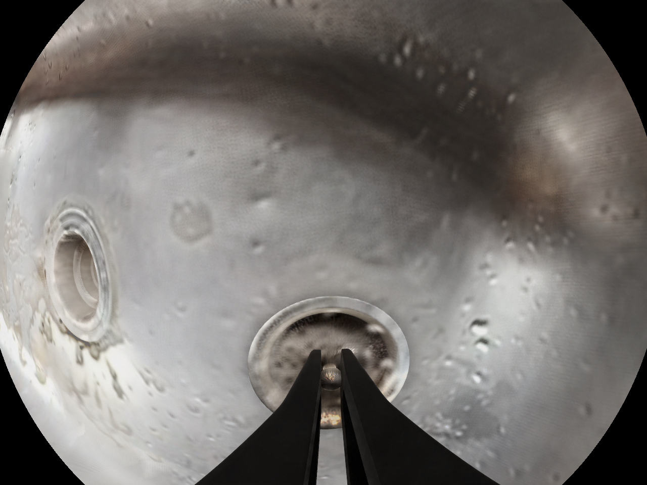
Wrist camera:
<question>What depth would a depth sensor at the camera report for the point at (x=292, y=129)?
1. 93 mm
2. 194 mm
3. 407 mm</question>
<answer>1</answer>
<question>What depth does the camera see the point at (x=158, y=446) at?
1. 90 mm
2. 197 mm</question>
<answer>1</answer>
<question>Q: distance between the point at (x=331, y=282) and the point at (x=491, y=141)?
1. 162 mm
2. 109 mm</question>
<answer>2</answer>
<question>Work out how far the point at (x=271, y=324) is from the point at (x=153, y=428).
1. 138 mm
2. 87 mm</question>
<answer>1</answer>
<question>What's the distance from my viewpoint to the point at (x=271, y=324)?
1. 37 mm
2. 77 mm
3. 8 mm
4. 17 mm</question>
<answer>2</answer>
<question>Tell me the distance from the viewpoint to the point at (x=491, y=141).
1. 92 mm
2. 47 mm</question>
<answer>1</answer>
